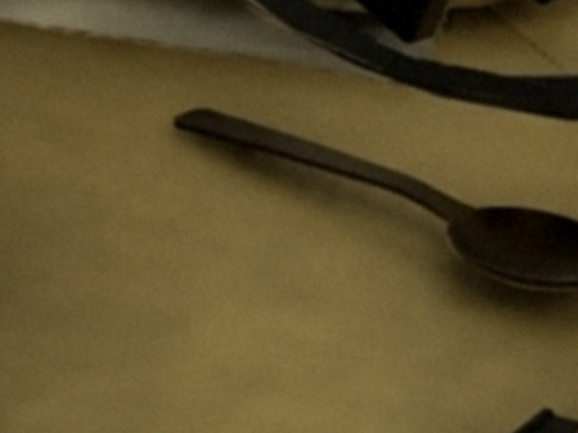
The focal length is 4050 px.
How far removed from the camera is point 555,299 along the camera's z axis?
2.887 feet

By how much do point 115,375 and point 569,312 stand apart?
10.4 centimetres

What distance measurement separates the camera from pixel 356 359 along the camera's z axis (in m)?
0.849

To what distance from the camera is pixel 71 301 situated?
868mm

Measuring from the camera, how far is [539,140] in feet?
3.155

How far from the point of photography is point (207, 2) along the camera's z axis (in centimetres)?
102.8

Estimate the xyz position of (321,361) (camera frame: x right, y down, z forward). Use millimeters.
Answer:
(7, 30, 847)

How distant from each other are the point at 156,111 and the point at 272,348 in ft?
0.427

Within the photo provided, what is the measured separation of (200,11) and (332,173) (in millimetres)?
113

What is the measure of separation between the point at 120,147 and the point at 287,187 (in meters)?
0.043

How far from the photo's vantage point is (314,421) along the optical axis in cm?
82.2

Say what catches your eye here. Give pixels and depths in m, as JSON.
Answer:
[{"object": "spoon", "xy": [539, 256], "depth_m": 0.892}]

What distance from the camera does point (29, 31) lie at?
1.010 metres

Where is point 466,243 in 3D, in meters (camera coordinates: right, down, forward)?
(0.039, 0.006, 0.892)

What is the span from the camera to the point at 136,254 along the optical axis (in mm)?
892

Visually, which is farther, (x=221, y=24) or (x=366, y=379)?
(x=221, y=24)

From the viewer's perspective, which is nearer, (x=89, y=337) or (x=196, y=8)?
(x=89, y=337)

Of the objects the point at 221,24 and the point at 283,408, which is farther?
the point at 221,24
